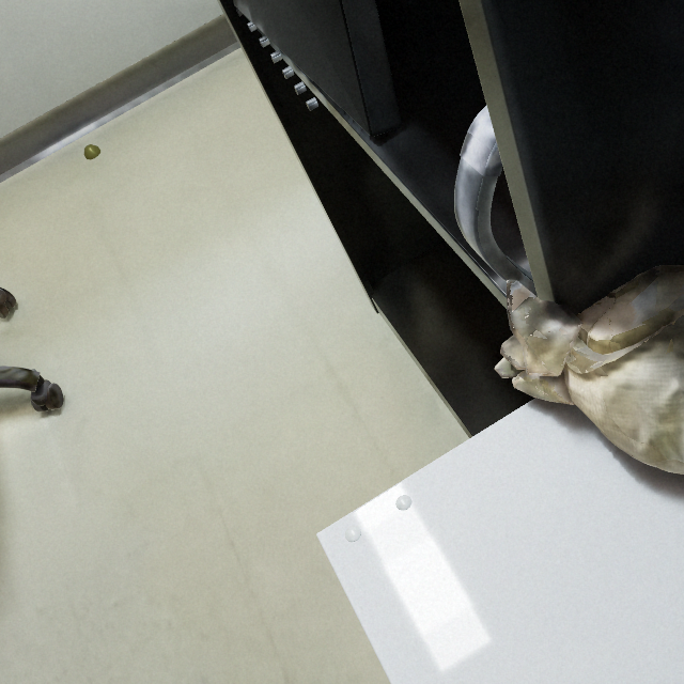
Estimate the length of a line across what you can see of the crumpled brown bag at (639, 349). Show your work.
Real span: about 11.7 cm
Opposite edges: (628, 281), (658, 468)
Span in the image = sqrt((658 - 628)^2 + (468 - 281)^2) = 189 px
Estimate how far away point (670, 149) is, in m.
0.502
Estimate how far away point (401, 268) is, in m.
1.757
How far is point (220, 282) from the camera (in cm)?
196.3
